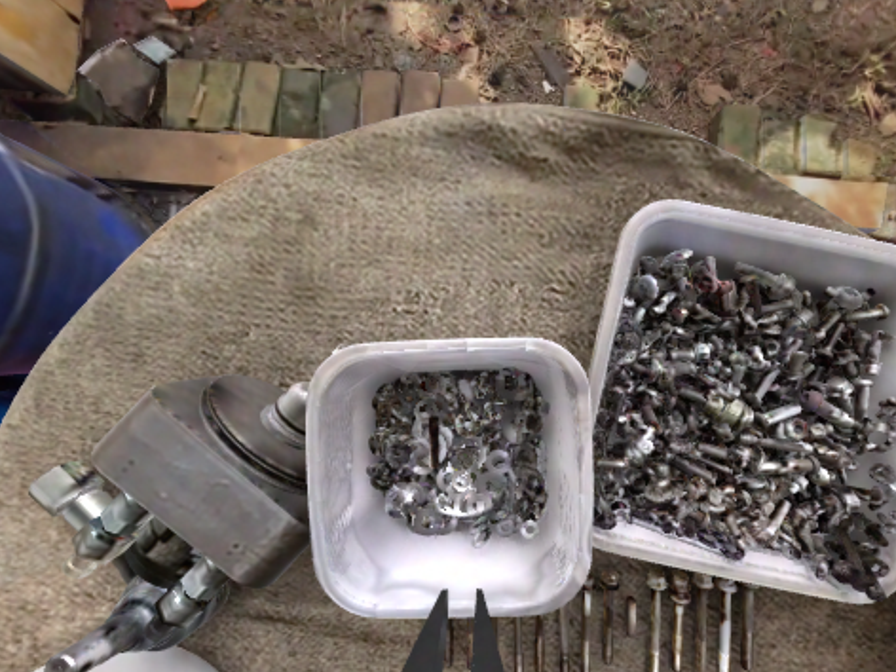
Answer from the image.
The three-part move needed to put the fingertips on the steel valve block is 9.1 cm left, 1.1 cm up and 3.3 cm forward.
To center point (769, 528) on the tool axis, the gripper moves 13.3 cm right and 2.9 cm down.
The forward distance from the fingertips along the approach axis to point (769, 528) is 6.3 cm.
